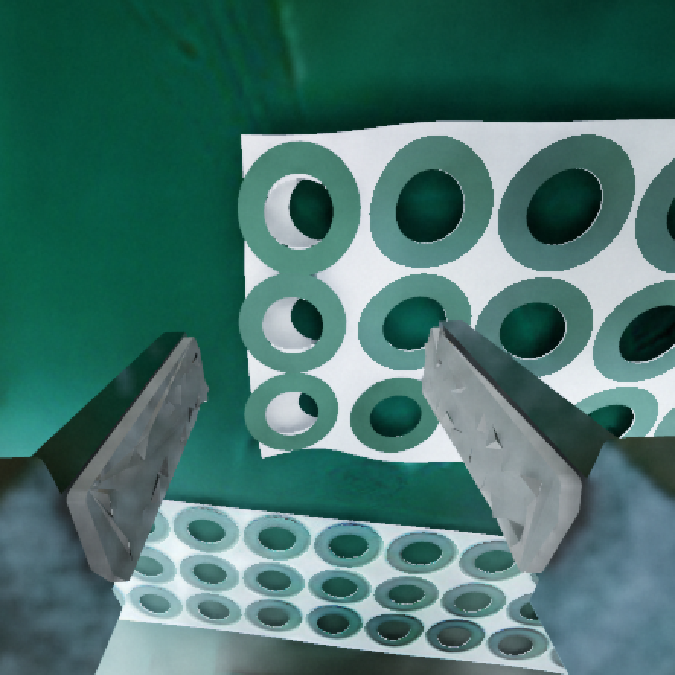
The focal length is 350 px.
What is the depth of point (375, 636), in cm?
19.5
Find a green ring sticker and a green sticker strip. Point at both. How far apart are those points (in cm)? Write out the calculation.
Green ring sticker: pixel (285, 363), depth ≈ 11.0 cm
Green sticker strip: pixel (300, 567), depth ≈ 17.2 cm
Gap across the image ≈ 10.2 cm
Depth gap = 17.2 − 11.0 = 6.2 cm
Distance = √(gap across the image² + depth gap²) = √(10.2² + 6.2²) = 11.9 cm
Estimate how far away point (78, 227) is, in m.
0.103
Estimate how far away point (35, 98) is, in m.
0.089
